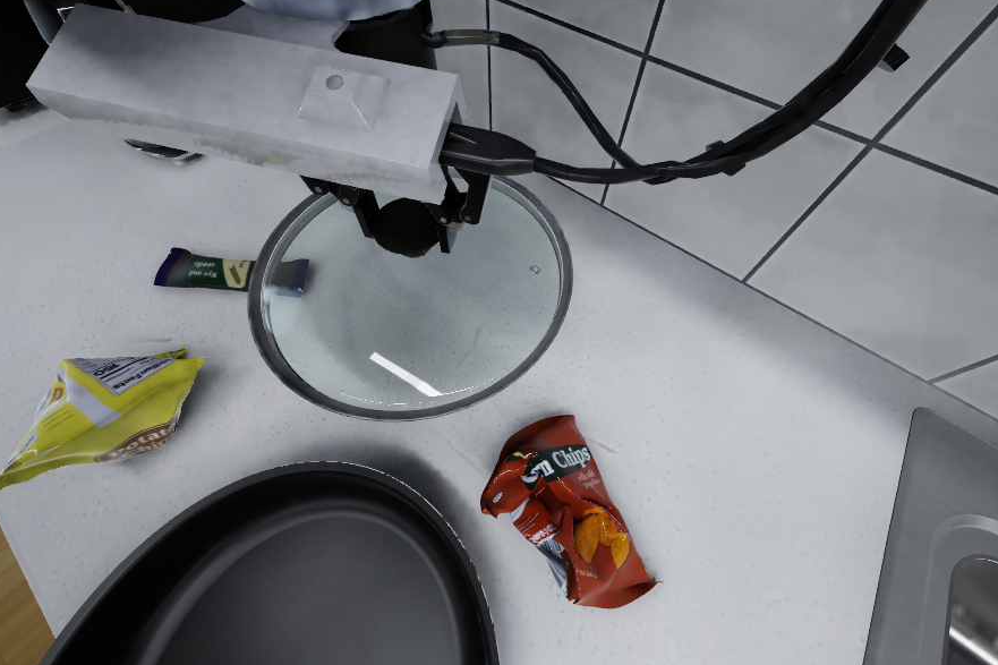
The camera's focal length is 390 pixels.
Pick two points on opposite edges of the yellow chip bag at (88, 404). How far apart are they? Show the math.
Actual size ≈ 8.7 cm
Edge pixels: (77, 358), (103, 461)
Size in the image = √((103 − 77)² + (461 − 358)²) = 106 px
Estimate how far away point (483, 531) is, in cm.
32.4
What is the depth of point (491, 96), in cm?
53.9
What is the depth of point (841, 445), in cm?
37.4
